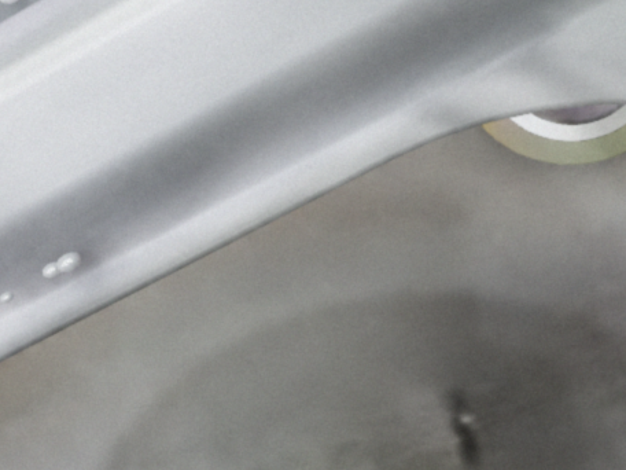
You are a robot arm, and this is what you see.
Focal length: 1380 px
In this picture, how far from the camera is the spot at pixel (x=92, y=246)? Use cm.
15

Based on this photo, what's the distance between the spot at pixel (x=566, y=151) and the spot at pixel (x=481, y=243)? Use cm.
3

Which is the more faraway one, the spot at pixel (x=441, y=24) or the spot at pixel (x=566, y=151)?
spot at pixel (x=566, y=151)

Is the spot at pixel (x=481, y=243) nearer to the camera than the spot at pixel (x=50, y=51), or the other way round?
spot at pixel (x=50, y=51)

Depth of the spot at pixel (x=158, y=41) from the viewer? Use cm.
14

